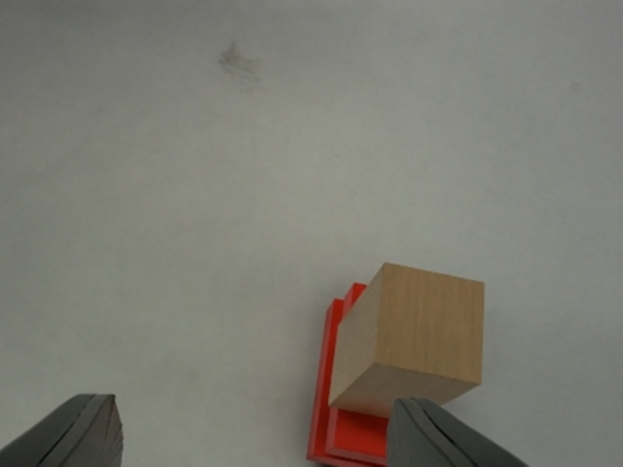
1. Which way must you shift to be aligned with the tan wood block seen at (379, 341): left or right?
Right.
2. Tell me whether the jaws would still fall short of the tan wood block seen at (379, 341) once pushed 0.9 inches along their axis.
Yes.
